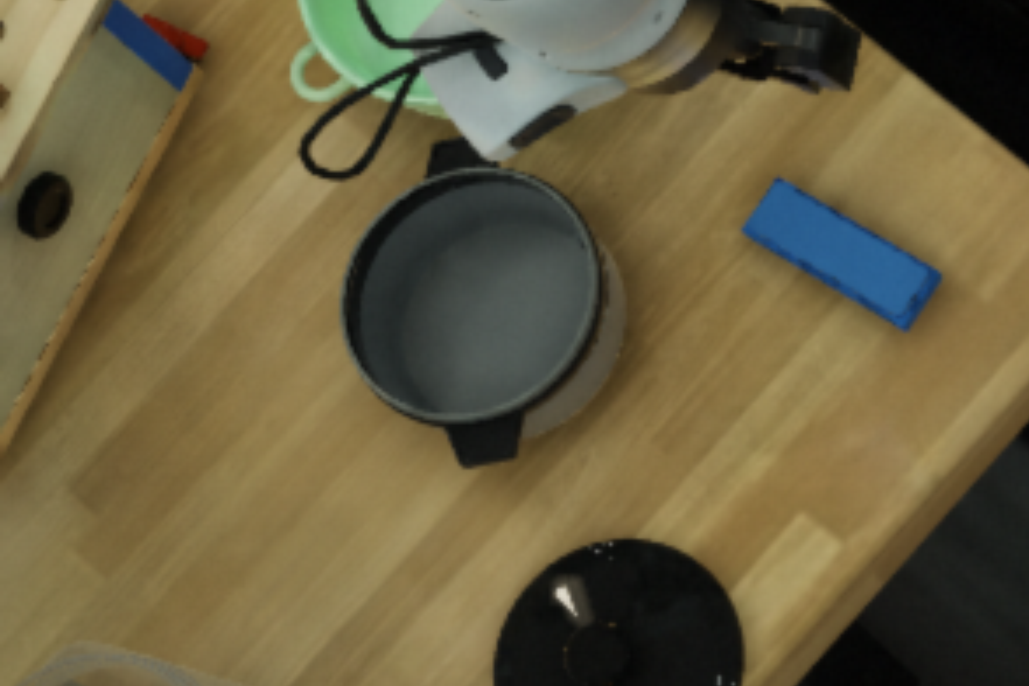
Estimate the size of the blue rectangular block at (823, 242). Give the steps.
True size ≈ 9.6 cm
Endpoints: (760, 204), (926, 304)
Apparent size = √((926 − 760)² + (304 − 204)²) = 194 px
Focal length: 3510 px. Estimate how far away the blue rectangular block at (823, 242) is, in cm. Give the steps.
Distance = focal length × true size ÷ apparent size = 3510 × 9.6 ÷ 194 = 173.7 cm
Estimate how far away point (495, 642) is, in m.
1.651
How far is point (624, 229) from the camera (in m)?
1.705
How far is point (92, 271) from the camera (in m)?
1.749
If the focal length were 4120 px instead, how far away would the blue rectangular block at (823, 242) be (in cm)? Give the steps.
Distance = focal length × true size ÷ apparent size = 4120 × 9.6 ÷ 194 = 203.9 cm
